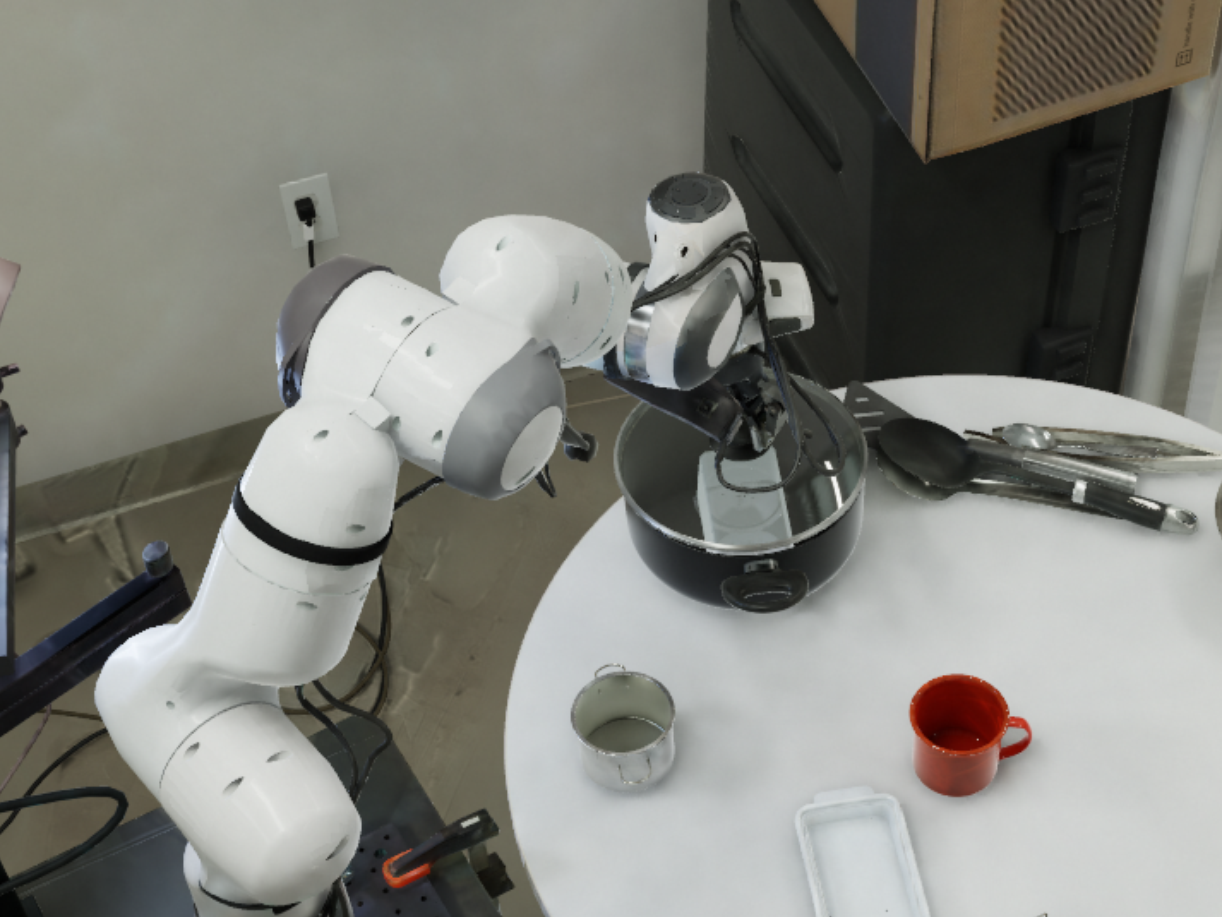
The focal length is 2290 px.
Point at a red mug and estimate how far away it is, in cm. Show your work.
Pixel: (969, 719)
Edge pixels: (915, 773), (1000, 692)
Apparent size = √((1000 − 915)² + (773 − 692)²) = 117 px
Actual size ≈ 11.2 cm
Depth = focal length × actual size / apparent size = 2290 × 11.2 / 117 = 219.2 cm
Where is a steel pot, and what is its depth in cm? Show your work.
Pixel: (628, 719)
Edge pixels: (572, 727), (671, 727)
Apparent size = 671 − 572 = 99 px
Actual size ≈ 9.2 cm
Depth = focal length × actual size / apparent size = 2290 × 9.2 / 99 = 212.8 cm
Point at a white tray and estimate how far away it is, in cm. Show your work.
Pixel: (869, 914)
Edge pixels: (809, 886), (914, 861)
Apparent size = √((914 − 809)² + (886 − 861)²) = 108 px
Actual size ≈ 9.9 cm
Depth = focal length × actual size / apparent size = 2290 × 9.9 / 108 = 209.9 cm
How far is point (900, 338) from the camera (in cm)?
275.1
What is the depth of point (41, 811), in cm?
303.3
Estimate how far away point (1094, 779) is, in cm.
214.3
